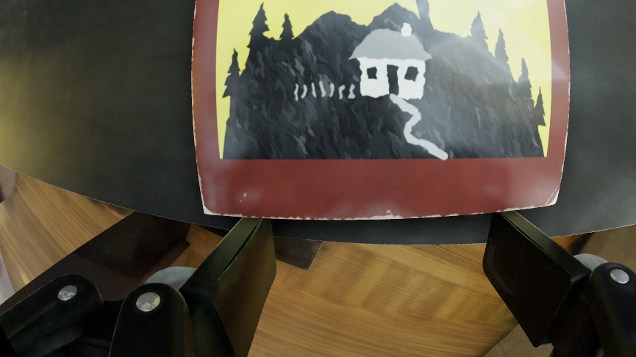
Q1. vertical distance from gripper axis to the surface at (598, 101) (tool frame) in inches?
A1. up 1.8

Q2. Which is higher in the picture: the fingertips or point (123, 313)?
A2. the fingertips

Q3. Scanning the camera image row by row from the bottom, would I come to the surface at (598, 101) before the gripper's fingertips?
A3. no

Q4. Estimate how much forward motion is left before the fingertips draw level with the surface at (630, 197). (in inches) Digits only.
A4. 0.3

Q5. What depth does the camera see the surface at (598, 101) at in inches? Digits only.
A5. 3.1

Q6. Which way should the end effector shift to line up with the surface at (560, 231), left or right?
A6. right

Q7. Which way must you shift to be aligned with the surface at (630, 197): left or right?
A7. right

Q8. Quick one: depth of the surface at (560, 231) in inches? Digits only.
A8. 3.5

